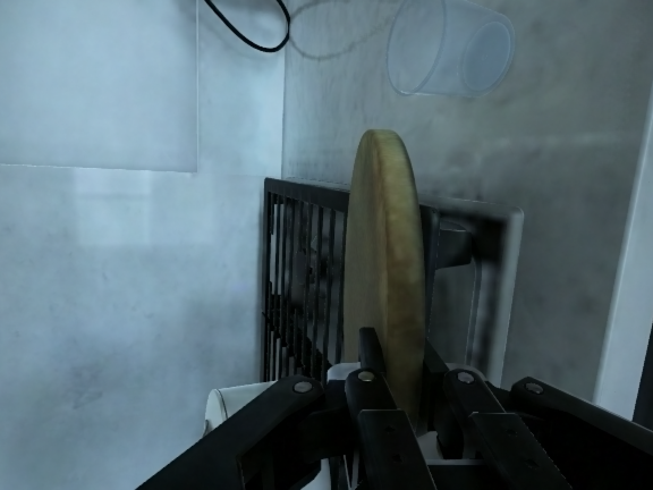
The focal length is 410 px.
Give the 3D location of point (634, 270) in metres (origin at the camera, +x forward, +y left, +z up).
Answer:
(0.219, -0.166, -0.014)

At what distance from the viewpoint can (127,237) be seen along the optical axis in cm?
69.6

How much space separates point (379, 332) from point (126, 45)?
71.3 centimetres

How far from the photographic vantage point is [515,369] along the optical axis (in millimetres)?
281

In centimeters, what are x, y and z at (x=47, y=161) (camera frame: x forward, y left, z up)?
(65.3, 44.5, 13.3)

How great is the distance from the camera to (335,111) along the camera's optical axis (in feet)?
1.790

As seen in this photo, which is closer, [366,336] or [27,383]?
[366,336]

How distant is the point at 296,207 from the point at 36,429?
58.3 cm

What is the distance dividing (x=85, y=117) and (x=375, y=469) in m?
0.748

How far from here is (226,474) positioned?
0.271ft

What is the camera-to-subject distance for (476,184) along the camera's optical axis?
12.22 inches

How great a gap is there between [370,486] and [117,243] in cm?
71.1

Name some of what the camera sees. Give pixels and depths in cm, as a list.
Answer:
- clear plastic cup (464, 62): 26.1 cm
- cast iron grate (310, 192): 50.9 cm
- round tan disc (376, 194): 16.6 cm

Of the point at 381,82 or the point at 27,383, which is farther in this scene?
the point at 27,383

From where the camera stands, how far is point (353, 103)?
496 mm

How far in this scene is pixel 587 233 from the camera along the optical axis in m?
0.232

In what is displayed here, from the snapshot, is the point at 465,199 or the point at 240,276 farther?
the point at 240,276

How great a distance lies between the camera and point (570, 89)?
0.784 feet
